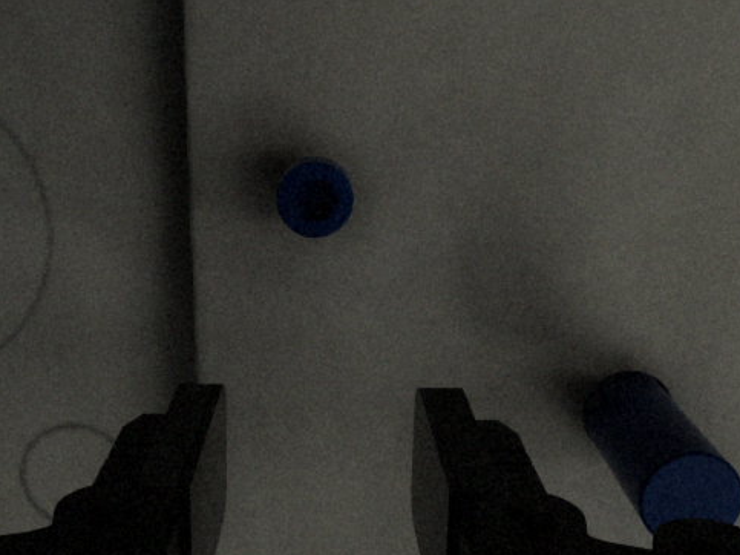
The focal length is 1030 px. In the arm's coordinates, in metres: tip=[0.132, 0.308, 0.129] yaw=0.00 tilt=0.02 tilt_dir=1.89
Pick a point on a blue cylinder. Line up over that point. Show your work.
Blue cylinder: at (673, 451)
Going straight down, the gripper lands at: (321, 371)
Gap right in the picture ≈ 0.055 m
Gap up in the picture ≈ 0.000 m
Picture right, in the arm's axes = (cos(yaw), sin(yaw)) = (cos(0.00), sin(0.00)) = (1.000, 0.000)
Picture up, in the arm's axes = (-sin(yaw), cos(yaw)) = (0.000, 1.000)
Move = gap right * picture right + gap up * picture up = 0.055 * (1.000, 0.000) + 0.000 * (0.000, 1.000) = (0.055, 0.000) m
Target = tip + move = (0.132, 0.308) + (0.055, 0.000) = (0.187, 0.308) m
Length of the move = sqrt(0.055^2 + 0.000^2) = 0.055 m
Lined up already (within 0.02 m)? 0.055 >= 0.02, so no
